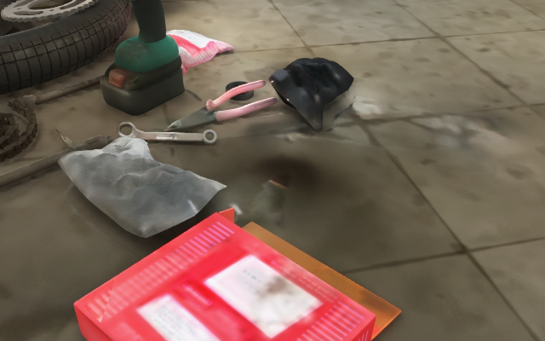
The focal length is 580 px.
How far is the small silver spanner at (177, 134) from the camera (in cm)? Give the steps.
True span ≈ 13.7 cm
Edges: (116, 129), (217, 138)
Span in pixels = √((217 - 116)² + (138 - 129)²) = 101 px
Depth = focal length × true span / span in pixels = 580 × 13.7 / 101 = 78.7 cm
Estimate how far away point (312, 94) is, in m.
0.86
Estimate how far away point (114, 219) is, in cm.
63.5
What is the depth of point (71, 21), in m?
0.92
